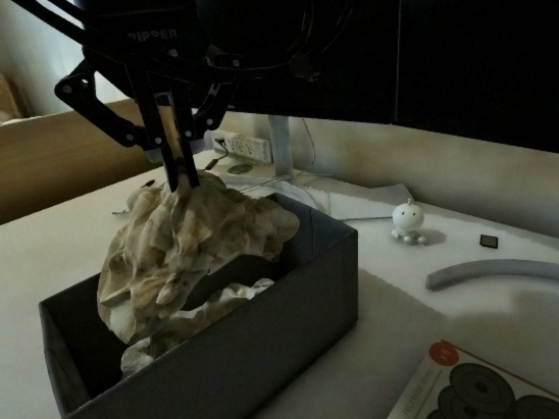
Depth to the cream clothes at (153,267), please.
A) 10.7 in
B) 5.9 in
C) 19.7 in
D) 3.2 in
A) 10.7 in

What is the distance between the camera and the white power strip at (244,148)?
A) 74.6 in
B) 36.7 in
B) 36.7 in

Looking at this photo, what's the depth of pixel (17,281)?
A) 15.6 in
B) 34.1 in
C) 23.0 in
C) 23.0 in

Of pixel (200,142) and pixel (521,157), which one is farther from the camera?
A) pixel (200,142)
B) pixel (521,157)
B) pixel (521,157)

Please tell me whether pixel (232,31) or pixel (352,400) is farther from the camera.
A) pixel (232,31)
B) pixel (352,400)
A) pixel (232,31)

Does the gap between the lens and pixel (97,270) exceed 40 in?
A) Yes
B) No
B) No

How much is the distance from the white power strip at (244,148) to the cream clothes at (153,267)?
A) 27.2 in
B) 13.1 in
A) 27.2 in

